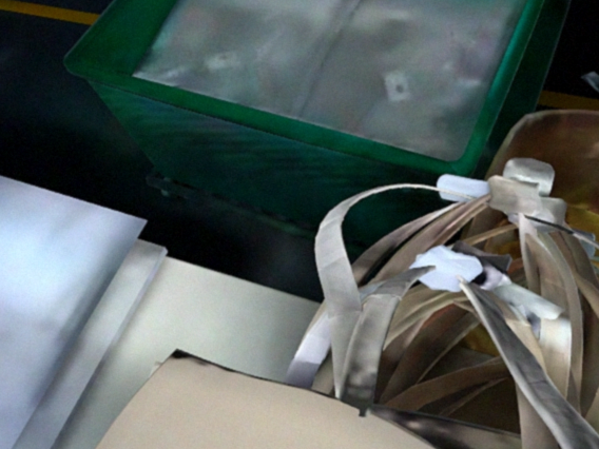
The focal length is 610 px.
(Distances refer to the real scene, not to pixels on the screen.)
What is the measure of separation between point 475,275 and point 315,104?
857mm

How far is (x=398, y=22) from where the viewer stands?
1.25 metres

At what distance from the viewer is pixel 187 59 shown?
4.281 ft

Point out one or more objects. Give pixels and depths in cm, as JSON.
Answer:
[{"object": "beige strip", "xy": [390, 270], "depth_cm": 42.0}]

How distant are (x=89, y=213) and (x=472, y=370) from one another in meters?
0.39

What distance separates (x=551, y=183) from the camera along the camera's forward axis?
487 mm

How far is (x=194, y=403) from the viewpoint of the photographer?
310 millimetres

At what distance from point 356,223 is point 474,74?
36.9cm

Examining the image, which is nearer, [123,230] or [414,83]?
[123,230]

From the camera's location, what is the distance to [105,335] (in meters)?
0.53

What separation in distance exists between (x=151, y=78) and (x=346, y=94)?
0.44 metres

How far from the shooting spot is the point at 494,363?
0.42 meters

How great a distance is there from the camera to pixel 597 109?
155.4 centimetres

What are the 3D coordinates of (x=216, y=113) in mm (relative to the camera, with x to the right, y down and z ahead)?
(-145, -195, 1065)

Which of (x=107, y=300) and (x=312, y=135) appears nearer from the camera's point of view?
(x=107, y=300)

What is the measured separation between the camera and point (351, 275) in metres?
0.37

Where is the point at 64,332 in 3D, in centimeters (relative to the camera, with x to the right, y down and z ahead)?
(-20.4, 9.4, 52.7)

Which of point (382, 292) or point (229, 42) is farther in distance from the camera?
point (229, 42)
